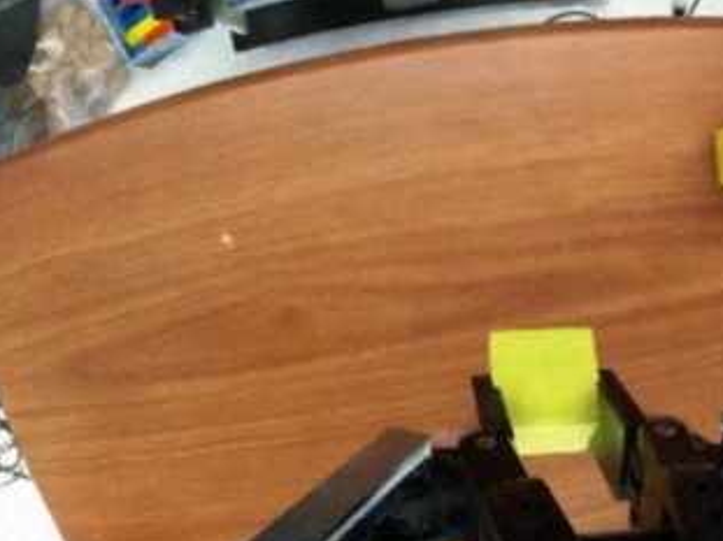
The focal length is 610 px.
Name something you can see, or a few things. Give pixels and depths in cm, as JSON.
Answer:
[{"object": "yellow triangle block", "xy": [533, 384], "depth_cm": 15.4}]

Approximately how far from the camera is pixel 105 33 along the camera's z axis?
996 mm

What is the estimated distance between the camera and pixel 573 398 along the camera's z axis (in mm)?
150

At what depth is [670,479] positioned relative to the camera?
9.3cm

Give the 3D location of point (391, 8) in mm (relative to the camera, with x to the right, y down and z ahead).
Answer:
(37, -418, 910)

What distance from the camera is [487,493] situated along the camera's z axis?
0.097 m

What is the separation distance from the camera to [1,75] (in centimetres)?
93.6

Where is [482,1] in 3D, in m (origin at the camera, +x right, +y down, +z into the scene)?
(0.178, -0.435, 0.900)

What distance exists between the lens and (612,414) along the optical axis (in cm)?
13.5

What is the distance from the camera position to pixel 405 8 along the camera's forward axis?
91.6 cm

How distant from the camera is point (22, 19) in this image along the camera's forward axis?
0.984 meters
